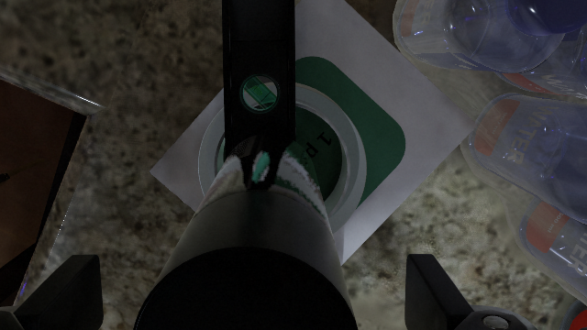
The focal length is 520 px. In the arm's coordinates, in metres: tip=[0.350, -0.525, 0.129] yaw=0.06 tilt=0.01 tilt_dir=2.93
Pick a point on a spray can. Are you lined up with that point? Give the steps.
Spray can: at (288, 170)
Going straight down, the gripper lands at: (269, 178)
Error right in the image ≈ 0.009 m
Error up in the image ≈ 0.021 m
Image right, in the arm's axes = (cos(yaw), sin(yaw)) = (cos(0.06), sin(0.06)) = (0.998, 0.060)
Image up, in the arm's axes = (-sin(yaw), cos(yaw)) = (-0.060, 0.998)
Move = error right · image right + error up · image up = 0.009 · (0.998, 0.060) + 0.021 · (-0.060, 0.998) = (0.008, 0.021) m
New position = tip + move = (0.350, -0.525) + (0.008, 0.021) = (0.358, -0.504) m
Length of the move = √(0.008² + 0.021²) = 0.022 m
Lined up (within 0.02 m)? 0.022 ≥ 0.02, so no
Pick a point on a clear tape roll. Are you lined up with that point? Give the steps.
Clear tape roll: at (352, 192)
Going straight down, the gripper lands at: (269, 178)
Error right in the image ≈ 0.047 m
Error up in the image ≈ -0.014 m
Image right, in the arm's axes = (cos(yaw), sin(yaw)) = (cos(0.06), sin(0.06)) = (0.998, 0.060)
Image up, in the arm's axes = (-sin(yaw), cos(yaw)) = (-0.060, 0.998)
Move = error right · image right + error up · image up = 0.047 · (0.998, 0.060) + (-0.014) · (-0.060, 0.998) = (0.048, -0.011) m
New position = tip + move = (0.350, -0.525) + (0.048, -0.011) = (0.398, -0.536) m
Length of the move = √(0.048² + (-0.011)²) = 0.049 m
Lined up (within 0.02 m)? 0.049 ≥ 0.02, so no
